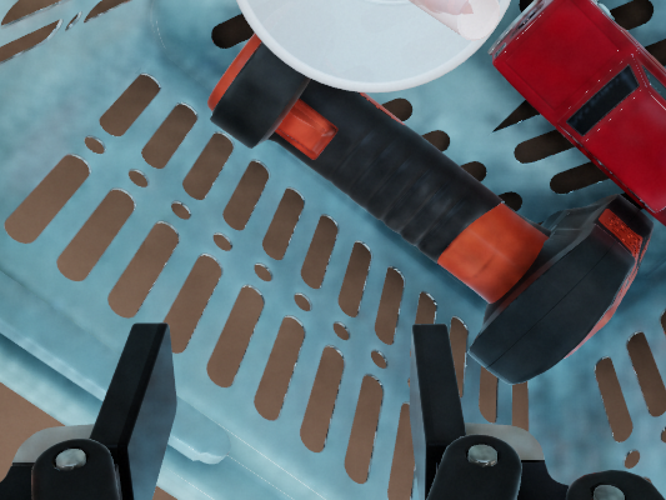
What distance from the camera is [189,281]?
0.46 m

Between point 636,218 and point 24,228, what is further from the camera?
point 24,228

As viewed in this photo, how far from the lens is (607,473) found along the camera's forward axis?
0.13 meters

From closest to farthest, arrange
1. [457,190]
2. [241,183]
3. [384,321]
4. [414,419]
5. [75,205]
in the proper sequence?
[414,419] → [75,205] → [457,190] → [241,183] → [384,321]

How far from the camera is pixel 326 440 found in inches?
12.11

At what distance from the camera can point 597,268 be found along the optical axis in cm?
32.0

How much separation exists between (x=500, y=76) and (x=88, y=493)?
0.29 metres

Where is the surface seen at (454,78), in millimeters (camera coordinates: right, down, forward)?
(51, -72, 383)

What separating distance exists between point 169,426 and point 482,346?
182mm

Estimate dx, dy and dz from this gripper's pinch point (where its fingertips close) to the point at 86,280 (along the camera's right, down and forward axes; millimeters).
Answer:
(-67, -13, 99)

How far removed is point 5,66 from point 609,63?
0.21 meters

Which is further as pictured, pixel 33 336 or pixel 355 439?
pixel 355 439

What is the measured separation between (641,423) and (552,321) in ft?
0.27

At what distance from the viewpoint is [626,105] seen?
0.34 metres

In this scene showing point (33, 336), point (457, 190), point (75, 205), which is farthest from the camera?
point (457, 190)

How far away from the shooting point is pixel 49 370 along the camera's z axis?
26.3 cm

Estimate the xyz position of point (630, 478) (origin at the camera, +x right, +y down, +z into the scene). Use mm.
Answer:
(43, 33, 133)

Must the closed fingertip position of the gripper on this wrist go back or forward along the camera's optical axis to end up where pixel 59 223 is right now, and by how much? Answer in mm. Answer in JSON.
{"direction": "forward", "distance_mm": 106}

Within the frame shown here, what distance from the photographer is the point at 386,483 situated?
31.4cm

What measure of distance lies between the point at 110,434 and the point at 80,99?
0.689ft

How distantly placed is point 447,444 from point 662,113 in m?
0.23

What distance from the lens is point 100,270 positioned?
0.29m

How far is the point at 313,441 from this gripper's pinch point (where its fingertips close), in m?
0.32

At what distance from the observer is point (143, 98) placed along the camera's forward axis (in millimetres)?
410

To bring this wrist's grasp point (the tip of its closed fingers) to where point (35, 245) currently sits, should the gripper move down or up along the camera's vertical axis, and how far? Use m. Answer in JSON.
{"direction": "up", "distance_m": 0.024}

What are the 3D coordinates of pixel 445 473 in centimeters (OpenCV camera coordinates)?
(1.6, 3.2, 13.2)

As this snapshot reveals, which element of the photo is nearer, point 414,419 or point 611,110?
point 414,419
